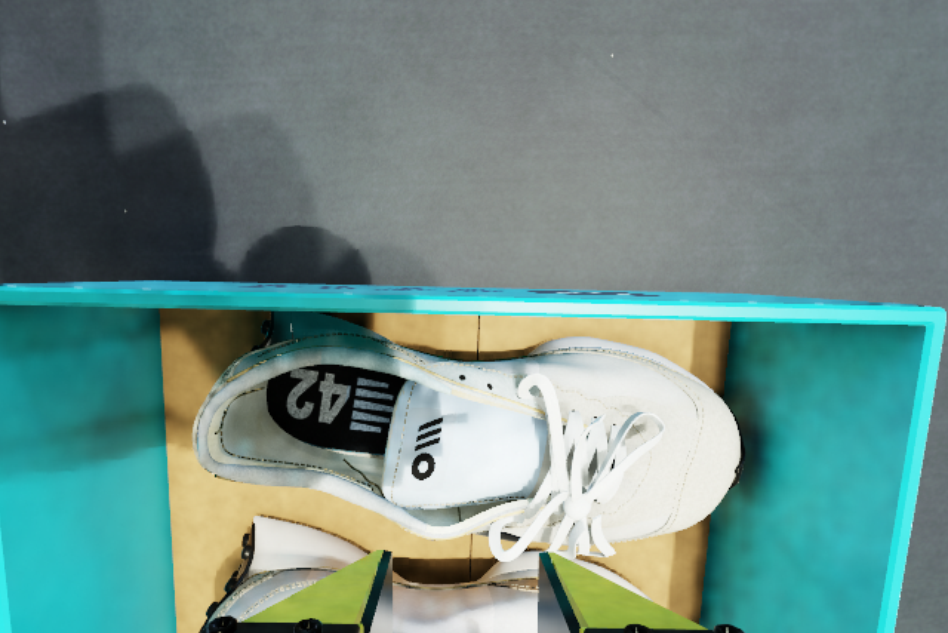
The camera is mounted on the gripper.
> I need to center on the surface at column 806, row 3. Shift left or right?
right
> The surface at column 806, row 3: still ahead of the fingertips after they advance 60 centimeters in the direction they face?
no
